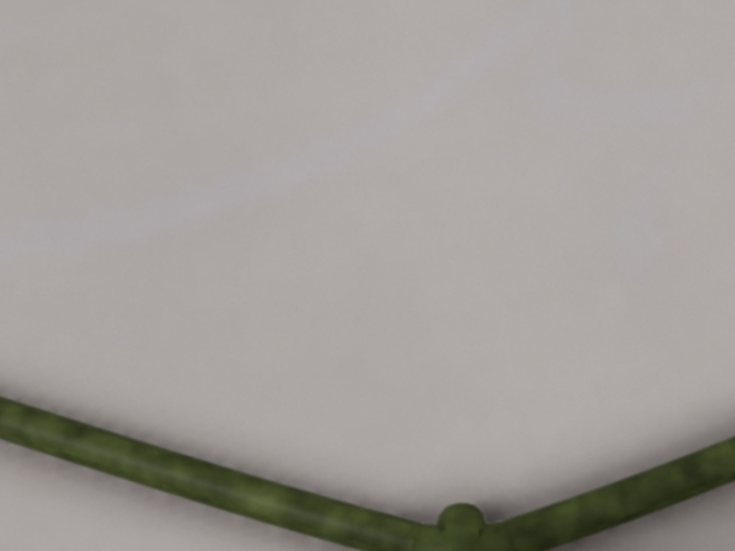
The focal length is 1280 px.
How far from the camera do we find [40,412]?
0.424 feet

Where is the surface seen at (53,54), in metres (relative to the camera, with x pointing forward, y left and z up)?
(0.153, 0.037, 0.026)

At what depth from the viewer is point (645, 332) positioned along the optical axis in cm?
13.4

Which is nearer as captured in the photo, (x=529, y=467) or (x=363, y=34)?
(x=529, y=467)

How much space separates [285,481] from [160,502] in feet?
0.041

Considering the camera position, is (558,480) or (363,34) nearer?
(558,480)

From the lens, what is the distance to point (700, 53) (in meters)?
0.148

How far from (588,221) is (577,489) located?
30mm

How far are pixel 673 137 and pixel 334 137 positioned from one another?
3.8cm

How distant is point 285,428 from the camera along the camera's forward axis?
5.20 inches

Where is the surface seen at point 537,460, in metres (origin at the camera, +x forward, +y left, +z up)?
(0.129, -0.017, -0.019)

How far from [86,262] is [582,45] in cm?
6.2

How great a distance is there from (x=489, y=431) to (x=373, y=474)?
0.013m

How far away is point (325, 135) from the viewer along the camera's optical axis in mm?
146

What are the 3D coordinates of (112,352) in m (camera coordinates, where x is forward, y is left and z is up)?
(0.137, 0.027, -0.008)

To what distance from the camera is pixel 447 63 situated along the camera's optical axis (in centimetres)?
15.0

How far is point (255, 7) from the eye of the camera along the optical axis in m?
0.154

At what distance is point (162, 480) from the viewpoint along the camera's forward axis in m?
0.126

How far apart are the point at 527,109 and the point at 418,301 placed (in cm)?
2.7

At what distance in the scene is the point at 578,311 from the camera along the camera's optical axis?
13.5 centimetres
